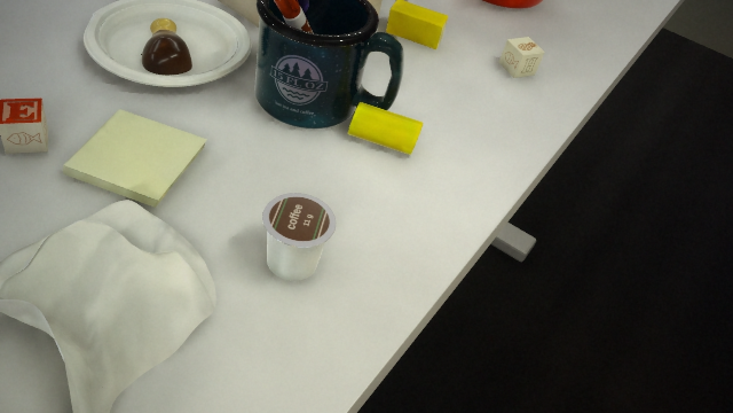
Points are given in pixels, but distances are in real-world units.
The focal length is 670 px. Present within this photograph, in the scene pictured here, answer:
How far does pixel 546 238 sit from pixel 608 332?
0.287 metres

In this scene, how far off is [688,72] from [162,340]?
8.153 feet

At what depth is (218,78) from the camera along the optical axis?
60.6 centimetres

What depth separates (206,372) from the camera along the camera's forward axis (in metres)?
0.417

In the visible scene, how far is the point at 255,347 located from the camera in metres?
0.435

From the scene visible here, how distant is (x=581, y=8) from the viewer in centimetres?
87.6

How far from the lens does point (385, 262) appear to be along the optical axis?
50.7 cm

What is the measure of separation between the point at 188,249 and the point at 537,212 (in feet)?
4.636

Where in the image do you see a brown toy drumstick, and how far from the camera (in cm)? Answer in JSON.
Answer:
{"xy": [159, 47], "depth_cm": 60.9}

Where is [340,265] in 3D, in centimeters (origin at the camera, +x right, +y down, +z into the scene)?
(-1.9, 4.3, 49.7)

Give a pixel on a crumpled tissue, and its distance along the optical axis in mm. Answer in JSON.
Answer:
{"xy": [92, 303], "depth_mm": 423}

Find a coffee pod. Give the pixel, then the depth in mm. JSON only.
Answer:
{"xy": [283, 223], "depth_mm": 452}

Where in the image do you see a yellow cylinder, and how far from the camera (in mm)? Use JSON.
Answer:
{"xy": [387, 132], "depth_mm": 584}

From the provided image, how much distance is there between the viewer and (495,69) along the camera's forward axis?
2.398ft

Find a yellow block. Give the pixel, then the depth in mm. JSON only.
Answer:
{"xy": [430, 33], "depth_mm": 726}

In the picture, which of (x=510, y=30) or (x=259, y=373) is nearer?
(x=259, y=373)

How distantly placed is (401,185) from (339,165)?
0.055m

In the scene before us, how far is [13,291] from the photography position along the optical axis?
422 millimetres

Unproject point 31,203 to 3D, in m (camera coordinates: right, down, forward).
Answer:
(-0.241, -0.002, 0.485)

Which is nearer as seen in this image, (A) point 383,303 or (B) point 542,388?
(A) point 383,303

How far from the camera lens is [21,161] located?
51.2cm

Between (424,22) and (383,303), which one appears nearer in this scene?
(383,303)
